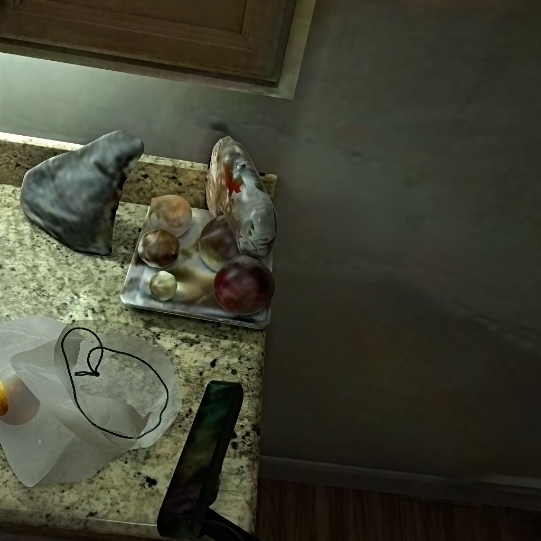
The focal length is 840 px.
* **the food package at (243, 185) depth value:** 1.36 meters
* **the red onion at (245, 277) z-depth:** 1.34 meters
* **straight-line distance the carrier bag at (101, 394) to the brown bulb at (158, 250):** 0.27 meters
